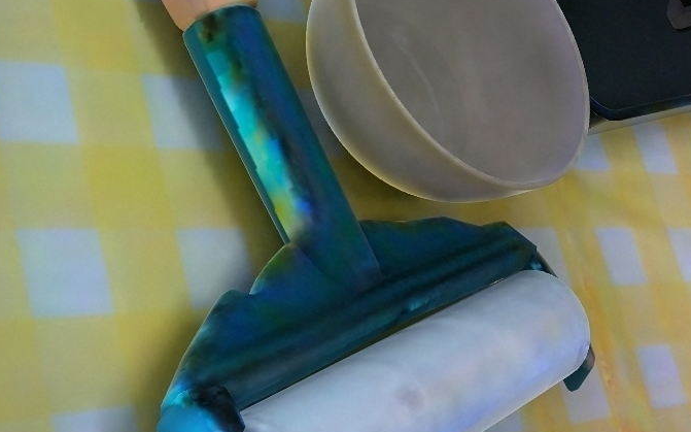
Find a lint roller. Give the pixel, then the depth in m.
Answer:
(316, 278), 0.390 m

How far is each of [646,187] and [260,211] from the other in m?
0.233

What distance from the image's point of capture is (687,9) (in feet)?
1.331

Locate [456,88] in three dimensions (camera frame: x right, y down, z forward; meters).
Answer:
(0.045, -0.051, 0.492)

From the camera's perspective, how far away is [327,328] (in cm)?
37.7

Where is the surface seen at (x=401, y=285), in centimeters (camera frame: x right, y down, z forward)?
(1.8, 2.3, 40.1)

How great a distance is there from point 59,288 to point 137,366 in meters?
0.033

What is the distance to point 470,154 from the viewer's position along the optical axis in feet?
1.568

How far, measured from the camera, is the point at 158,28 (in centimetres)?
41.9

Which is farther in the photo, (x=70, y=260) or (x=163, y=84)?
(x=163, y=84)

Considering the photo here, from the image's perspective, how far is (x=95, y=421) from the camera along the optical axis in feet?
1.138

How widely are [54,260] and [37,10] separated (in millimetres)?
85

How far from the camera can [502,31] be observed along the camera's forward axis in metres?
0.488

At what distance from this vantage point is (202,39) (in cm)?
40.5

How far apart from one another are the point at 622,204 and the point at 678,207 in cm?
4.4

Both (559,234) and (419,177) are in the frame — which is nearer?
(419,177)

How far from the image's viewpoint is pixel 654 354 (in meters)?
0.528

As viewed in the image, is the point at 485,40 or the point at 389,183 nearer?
the point at 389,183

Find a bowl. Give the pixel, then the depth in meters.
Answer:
(402, 57), 0.487 meters
